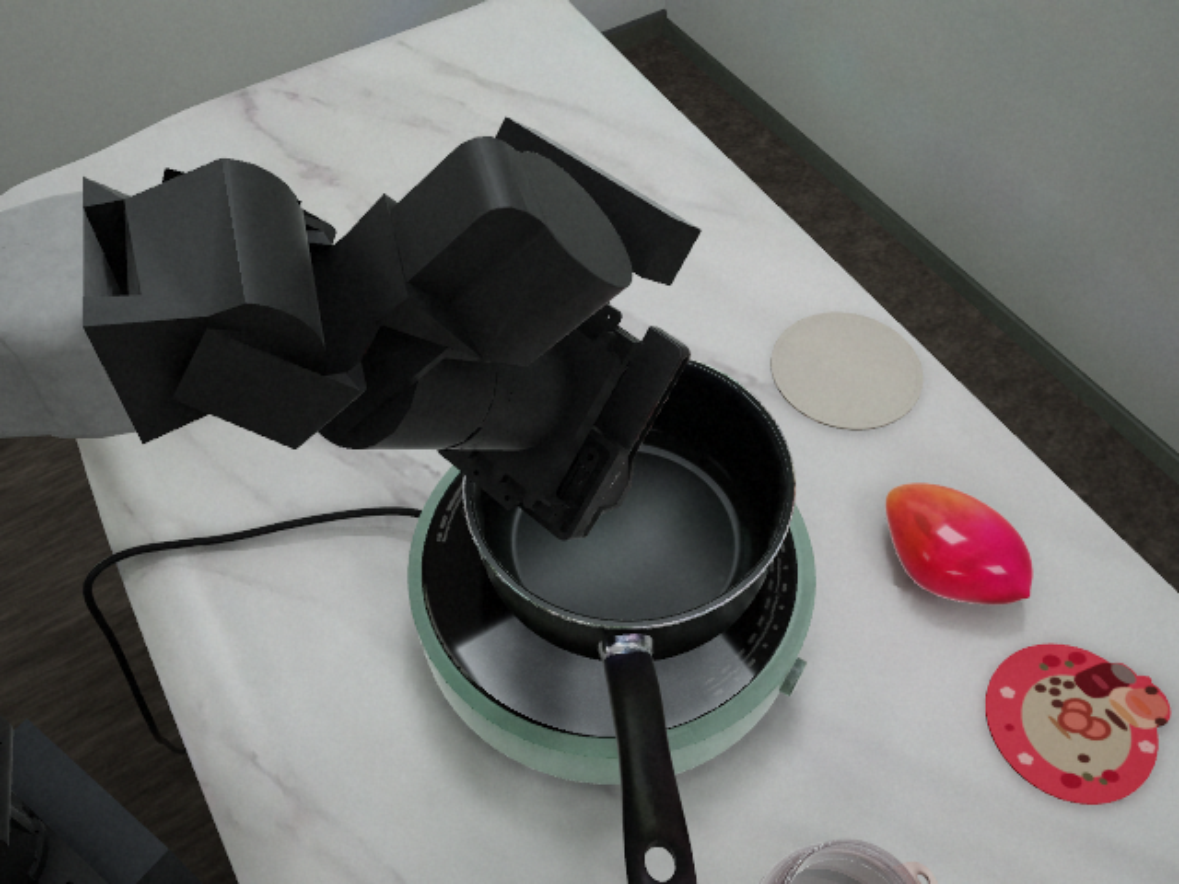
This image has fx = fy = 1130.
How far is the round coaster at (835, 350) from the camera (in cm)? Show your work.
Actual span ≈ 12.2 cm
Edges: (774, 346), (919, 395)
Span in pixels = √((919 − 774)² + (395 − 346)²) = 153 px
Depth = focal length × actual span ÷ span in pixels = 1130 × 12.2 ÷ 153 = 90.1 cm
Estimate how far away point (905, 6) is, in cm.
179.2
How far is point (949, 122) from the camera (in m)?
1.824
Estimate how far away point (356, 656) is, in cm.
77.5
